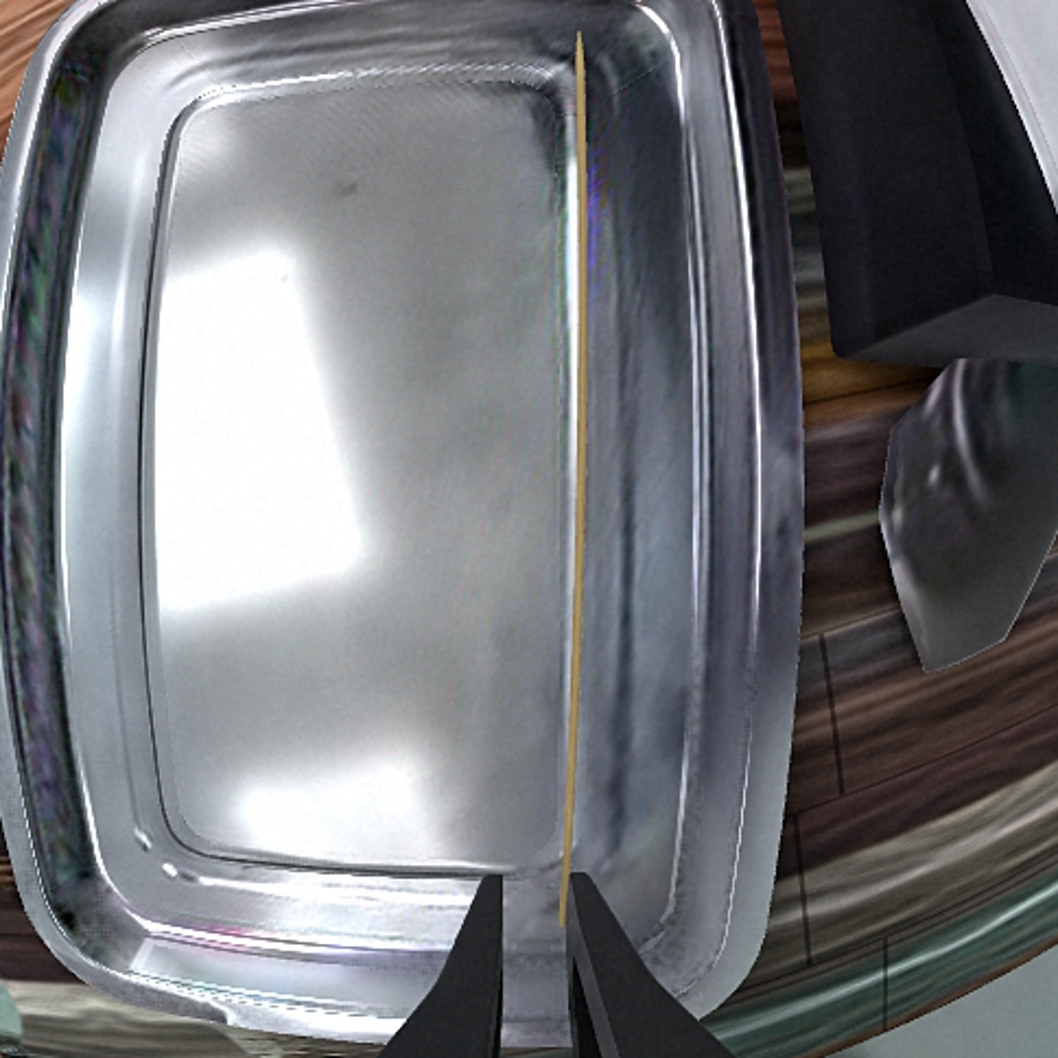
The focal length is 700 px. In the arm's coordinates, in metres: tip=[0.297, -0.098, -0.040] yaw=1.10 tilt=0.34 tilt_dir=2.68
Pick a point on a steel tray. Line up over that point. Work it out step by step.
Steel tray: pixel (171, 503)
Going straight down, the gripper lands at: (527, 787)
Error right in the picture ≈ -0.089 m
Error up in the picture ≈ 0.070 m
Picture right, in the arm's axes = (cos(yaw), sin(yaw)) = (cos(1.10), sin(1.10)) = (0.454, 0.891)
Picture up, in the arm's axes = (-sin(yaw), cos(yaw)) = (-0.891, 0.454)
Move = error right × picture right + error up × picture up = -0.089 × (0.454, 0.891) + 0.070 × (-0.891, 0.454) = (-0.103, -0.048) m
Target = tip + move = (0.297, -0.098) + (-0.103, -0.048) = (0.194, -0.146) m
Distance to move = √((-0.103)² + (-0.048)²) = 0.114 m
Lined up before the move (within 0.02 m)? 0.114 ≥ 0.02, so no
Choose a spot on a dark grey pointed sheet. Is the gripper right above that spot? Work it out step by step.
Dark grey pointed sheet: pixel (971, 519)
Going straight down, the gripper lands at: (527, 787)
Error right in the picture ≈ 0.112 m
Error up in the picture ≈ 0.067 m
Picture right, in the arm's axes = (cos(yaw), sin(yaw)) = (cos(1.10), sin(1.10)) = (0.454, 0.891)
Picture up, in the arm's axes = (-sin(yaw), cos(yaw)) = (-0.891, 0.454)
Move = error right × picture right + error up × picture up = 0.112 × (0.454, 0.891) + 0.067 × (-0.891, 0.454) = (-0.009, 0.130) m
Target = tip + move = (0.297, -0.098) + (-0.009, 0.130) = (0.288, 0.032) m
Distance to move = √((-0.009)² + 0.130²) = 0.130 m
Lined up (within 0.02 m)? 0.130 ≥ 0.02, so no
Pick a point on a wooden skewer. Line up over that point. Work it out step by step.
Wooden skewer: pixel (582, 416)
Going straight down, the gripper lands at: (527, 787)
Error right in the picture ≈ 0.013 m
Error up in the picture ≈ 0.090 m
Picture right, in the arm's axes = (cos(yaw), sin(yaw)) = (cos(1.10), sin(1.10)) = (0.454, 0.891)
Picture up, in the arm's axes = (-sin(yaw), cos(yaw)) = (-0.891, 0.454)
Move = error right × picture right + error up × picture up = 0.013 × (0.454, 0.891) + 0.090 × (-0.891, 0.454) = (-0.074, 0.052) m
Target = tip + move = (0.297, -0.098) + (-0.074, 0.052) = (0.223, -0.046) m
Distance to move = √((-0.074)² + 0.052²) = 0.090 m
Lined up before the move (within 0.02 m)? 0.090 ≥ 0.02, so no
